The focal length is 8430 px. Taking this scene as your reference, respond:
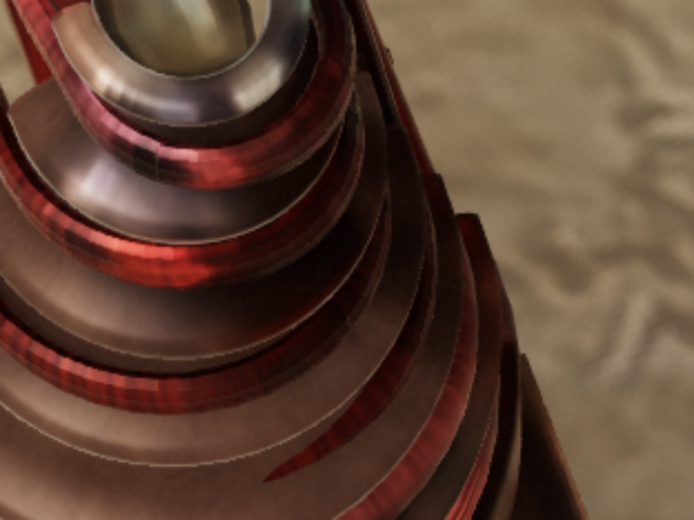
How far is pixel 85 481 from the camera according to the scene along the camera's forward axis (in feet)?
5.503

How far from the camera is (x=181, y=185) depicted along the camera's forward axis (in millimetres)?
1599

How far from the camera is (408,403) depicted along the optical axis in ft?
5.553

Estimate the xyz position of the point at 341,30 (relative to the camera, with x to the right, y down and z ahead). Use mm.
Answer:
(-1, -44, 1600)

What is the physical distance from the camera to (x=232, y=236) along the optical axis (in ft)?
5.273

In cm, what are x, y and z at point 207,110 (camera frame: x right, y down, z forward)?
(-2.6, -2.8, 157.7)

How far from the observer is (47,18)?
62.99 inches

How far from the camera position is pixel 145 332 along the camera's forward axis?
1.628 m

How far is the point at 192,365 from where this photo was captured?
64.76 inches

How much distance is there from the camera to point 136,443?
1654 millimetres

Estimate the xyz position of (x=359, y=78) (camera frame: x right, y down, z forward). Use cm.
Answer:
(0.2, -3.5, 165.1)

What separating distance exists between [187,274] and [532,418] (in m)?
0.192

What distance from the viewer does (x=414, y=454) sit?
170.1 cm
